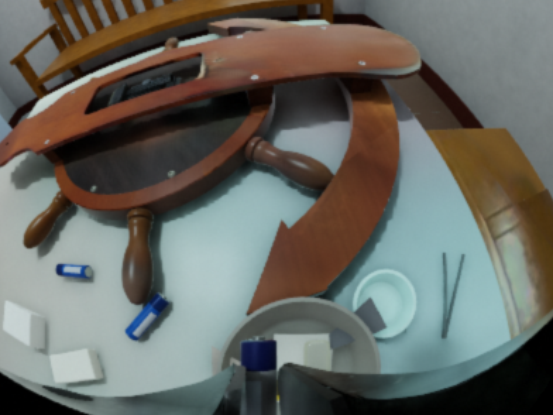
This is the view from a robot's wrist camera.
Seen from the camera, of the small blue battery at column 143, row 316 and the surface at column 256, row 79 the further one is the surface at column 256, row 79.
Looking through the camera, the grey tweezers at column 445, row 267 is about 19.1 centimeters away.
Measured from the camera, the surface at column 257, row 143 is 23.7 centimeters away.
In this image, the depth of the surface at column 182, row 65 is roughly 32.5 centimeters.
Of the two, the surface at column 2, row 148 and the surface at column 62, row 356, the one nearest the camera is the surface at column 62, row 356.
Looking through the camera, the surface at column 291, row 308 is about 16.8 centimeters away.
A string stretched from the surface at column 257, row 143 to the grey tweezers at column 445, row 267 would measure 21.6 centimeters.
